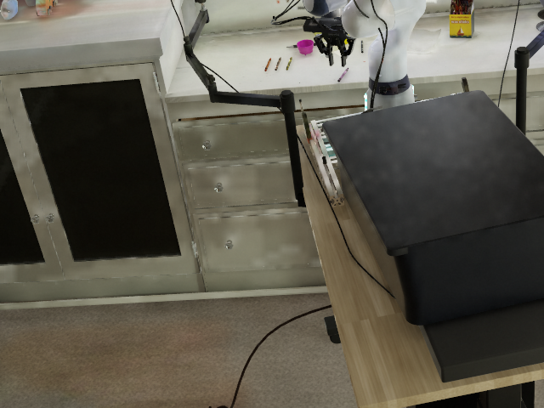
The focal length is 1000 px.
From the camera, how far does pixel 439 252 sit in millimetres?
2121

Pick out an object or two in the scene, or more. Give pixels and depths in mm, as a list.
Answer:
- cupboard door (132,202): 3578 mm
- drawer (268,188): 3464 mm
- crayon box (466,25): 3325 mm
- black storage box (425,222): 2170 mm

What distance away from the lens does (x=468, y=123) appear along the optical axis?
254.0 cm

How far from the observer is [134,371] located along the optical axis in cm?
348.2

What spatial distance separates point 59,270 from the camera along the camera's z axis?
3.78m

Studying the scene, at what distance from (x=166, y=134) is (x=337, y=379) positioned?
100.4 cm

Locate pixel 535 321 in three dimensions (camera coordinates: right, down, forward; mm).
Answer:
(572, 256, 2172)

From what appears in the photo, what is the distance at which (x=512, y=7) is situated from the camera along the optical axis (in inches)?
137.17

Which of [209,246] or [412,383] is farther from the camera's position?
[209,246]

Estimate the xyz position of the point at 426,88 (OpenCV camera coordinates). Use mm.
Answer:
(496, -370, 3211)

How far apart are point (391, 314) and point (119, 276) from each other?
5.523ft

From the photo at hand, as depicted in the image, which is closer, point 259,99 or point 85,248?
point 259,99

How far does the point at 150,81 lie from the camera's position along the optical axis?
327.1 cm

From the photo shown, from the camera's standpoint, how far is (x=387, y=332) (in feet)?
7.47

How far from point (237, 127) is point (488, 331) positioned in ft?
4.56

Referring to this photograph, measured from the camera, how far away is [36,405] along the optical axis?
3400 mm

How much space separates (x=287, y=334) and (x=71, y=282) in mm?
880

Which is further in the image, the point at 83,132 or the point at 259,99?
the point at 83,132
